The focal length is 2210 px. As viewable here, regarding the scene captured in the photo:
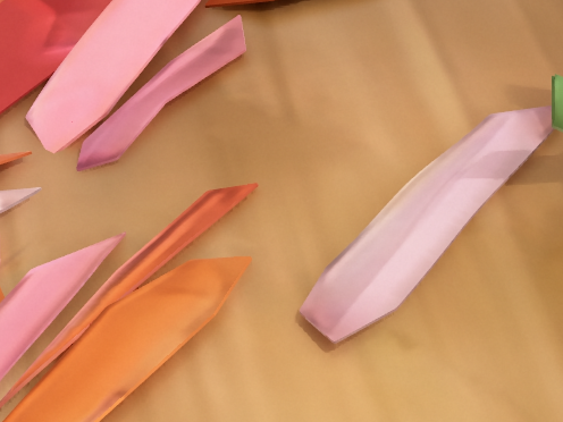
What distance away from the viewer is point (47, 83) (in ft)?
1.64

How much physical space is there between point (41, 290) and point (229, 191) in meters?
0.05

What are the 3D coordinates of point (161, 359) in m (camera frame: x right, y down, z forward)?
(-0.023, 0.028, 0.422)

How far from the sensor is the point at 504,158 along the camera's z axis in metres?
0.48

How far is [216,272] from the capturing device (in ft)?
1.46

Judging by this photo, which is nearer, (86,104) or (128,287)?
(128,287)

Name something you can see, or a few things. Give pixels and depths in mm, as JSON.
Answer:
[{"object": "pale lilac strip", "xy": [361, 273], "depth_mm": 444}, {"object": "red flat scrap", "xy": [40, 41], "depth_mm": 513}]

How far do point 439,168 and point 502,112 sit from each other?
0.087 feet

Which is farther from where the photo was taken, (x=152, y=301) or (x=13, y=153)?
(x=13, y=153)

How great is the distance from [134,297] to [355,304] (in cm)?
4.4

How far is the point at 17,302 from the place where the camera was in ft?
1.43

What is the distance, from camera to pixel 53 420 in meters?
0.41

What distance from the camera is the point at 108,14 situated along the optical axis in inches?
20.52

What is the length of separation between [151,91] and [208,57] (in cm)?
1.9

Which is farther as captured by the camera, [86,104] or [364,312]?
[86,104]

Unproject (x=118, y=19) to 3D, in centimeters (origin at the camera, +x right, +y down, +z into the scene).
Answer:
(-3.8, -4.5, 51.8)

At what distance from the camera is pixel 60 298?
43.6 cm

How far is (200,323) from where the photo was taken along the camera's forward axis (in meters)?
0.43
